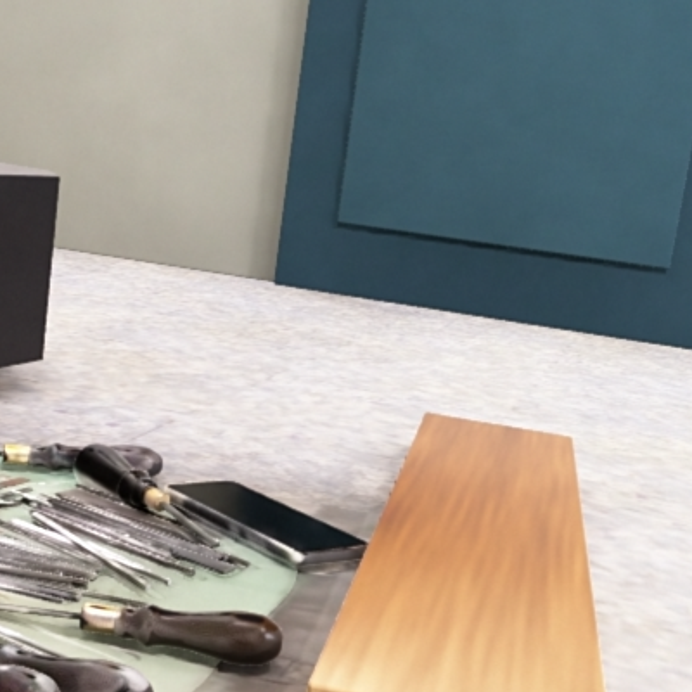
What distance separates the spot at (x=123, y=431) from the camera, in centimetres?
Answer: 125.4 cm
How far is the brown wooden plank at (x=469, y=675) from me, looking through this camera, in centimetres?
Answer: 68.7 cm
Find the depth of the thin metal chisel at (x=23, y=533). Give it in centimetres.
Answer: 90.4 cm
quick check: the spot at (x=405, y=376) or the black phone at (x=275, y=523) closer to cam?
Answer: the black phone at (x=275, y=523)
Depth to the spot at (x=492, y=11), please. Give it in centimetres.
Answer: 237.9 cm
